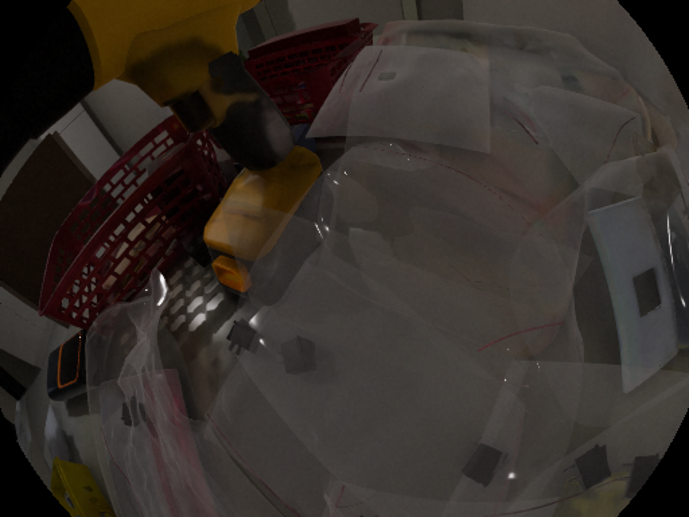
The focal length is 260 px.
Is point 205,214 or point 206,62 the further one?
point 205,214

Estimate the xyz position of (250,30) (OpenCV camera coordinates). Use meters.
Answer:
(-0.601, -1.465, 1.125)

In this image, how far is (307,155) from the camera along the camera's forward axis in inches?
6.33

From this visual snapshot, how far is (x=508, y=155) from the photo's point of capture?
124mm

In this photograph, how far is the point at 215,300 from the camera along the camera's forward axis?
184mm

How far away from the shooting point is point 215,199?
0.733 feet

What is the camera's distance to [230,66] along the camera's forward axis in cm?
9.5

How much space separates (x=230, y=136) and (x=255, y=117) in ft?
0.05

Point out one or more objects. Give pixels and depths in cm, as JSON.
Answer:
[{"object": "clear plastic bag", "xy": [141, 377], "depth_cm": 9.8}, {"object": "red basket", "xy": [207, 190], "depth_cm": 20.9}]

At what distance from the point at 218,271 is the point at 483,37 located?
1.384 ft

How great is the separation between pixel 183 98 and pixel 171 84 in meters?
0.01

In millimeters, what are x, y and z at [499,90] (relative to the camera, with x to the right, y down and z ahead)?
(133, -143, 160)

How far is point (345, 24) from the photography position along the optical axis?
0.28 metres

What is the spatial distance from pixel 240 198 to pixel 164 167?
0.08 meters

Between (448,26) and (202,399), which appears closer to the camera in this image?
(202,399)

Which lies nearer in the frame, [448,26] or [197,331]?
[197,331]

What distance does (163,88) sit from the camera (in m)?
0.07

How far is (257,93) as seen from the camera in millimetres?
116
